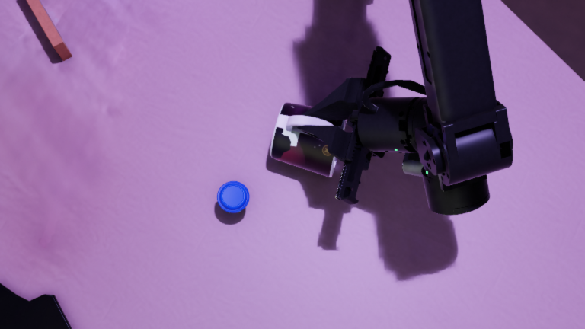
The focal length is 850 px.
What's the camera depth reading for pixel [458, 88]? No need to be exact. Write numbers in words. seventy-three centimetres
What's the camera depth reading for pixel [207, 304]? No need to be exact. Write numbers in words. one hundred centimetres
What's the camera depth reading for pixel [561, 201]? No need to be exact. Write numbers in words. one hundred three centimetres
